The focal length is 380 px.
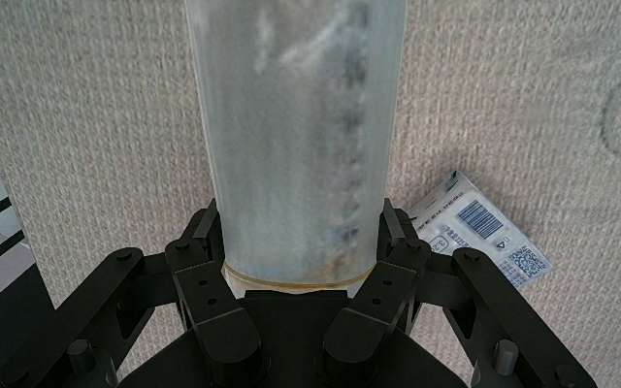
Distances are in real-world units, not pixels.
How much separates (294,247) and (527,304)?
7.8cm

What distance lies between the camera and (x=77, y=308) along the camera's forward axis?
10.6 centimetres

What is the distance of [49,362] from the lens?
0.09 m

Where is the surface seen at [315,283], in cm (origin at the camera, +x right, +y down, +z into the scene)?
(0.2, 3.6, 15.3)

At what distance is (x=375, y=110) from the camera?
127 mm

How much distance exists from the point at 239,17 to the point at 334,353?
9.3 centimetres

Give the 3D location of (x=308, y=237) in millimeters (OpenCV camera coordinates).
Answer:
(-1, 16, 143)

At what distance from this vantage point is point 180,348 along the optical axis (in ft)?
0.31

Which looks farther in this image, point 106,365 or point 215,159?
point 215,159

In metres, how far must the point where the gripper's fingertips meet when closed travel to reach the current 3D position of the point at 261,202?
0.04

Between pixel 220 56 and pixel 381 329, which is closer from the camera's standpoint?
pixel 381 329

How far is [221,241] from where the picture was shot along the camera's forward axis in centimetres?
16.1

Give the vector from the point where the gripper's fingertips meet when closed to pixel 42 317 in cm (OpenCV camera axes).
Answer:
(-40.2, 17.7, 39.6)

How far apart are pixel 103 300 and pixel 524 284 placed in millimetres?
272

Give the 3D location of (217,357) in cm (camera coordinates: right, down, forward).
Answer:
(-2.0, 3.5, 8.2)

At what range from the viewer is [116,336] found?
0.379ft

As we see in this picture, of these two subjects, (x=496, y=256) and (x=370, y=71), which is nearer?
(x=370, y=71)

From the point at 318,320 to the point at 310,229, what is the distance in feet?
0.14

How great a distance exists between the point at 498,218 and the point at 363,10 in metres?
0.19

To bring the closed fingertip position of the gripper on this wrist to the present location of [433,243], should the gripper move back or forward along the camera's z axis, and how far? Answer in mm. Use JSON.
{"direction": "forward", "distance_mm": 82}

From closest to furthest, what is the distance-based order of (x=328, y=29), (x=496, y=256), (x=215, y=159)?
(x=328, y=29)
(x=215, y=159)
(x=496, y=256)

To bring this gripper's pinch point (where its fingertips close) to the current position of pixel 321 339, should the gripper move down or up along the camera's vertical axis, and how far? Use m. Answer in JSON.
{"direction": "down", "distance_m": 0.027}

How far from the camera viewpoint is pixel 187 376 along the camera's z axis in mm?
88

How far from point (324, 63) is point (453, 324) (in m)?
0.10

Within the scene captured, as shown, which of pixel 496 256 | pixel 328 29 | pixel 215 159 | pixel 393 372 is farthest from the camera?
pixel 496 256

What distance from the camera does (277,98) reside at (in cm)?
11.8

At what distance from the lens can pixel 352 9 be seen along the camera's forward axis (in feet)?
0.36
